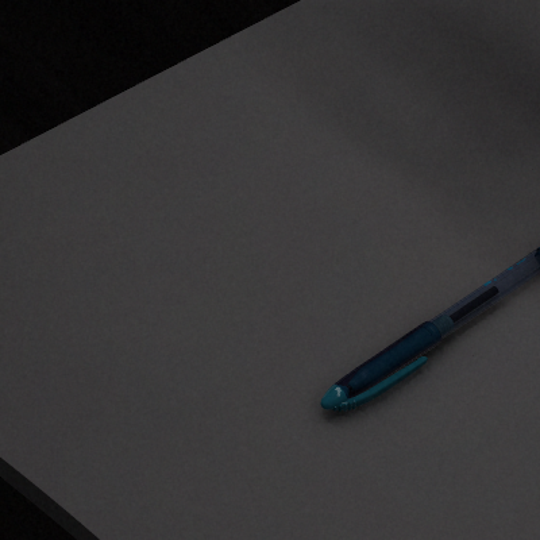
Please estimate how far the pen near (455, 313) lies from the pen cap near (361, 381). (in metres) Digits only.
0.06

